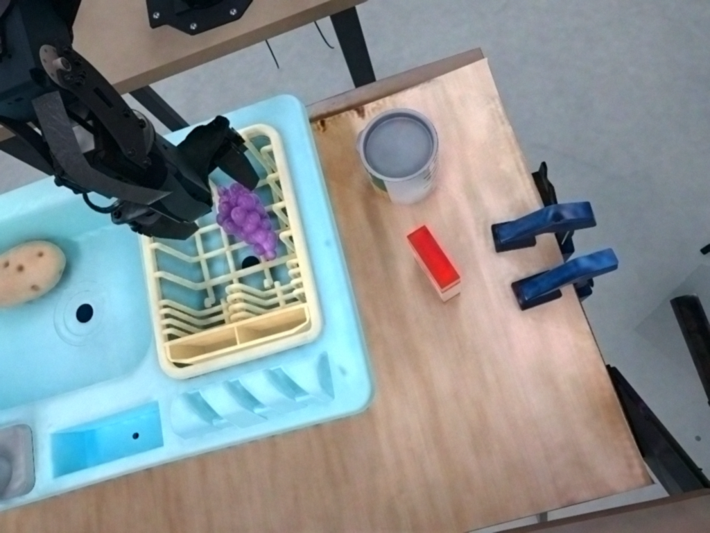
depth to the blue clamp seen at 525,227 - 403 millimeters
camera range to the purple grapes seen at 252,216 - 410 millimeters
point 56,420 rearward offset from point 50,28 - 155 millimeters
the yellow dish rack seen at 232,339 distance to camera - 414 millimeters
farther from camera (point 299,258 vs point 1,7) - Point 299,258
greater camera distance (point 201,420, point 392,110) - Point 392,110
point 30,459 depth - 384 millimeters
